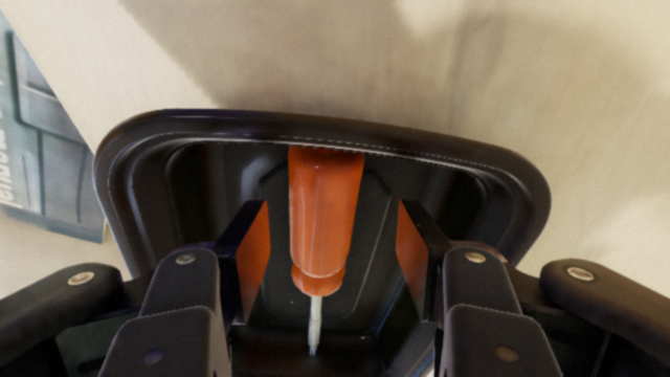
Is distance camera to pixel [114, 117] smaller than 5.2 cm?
nope
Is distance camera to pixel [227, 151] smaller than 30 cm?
yep
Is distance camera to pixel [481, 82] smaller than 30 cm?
yep
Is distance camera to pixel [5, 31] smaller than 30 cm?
yep
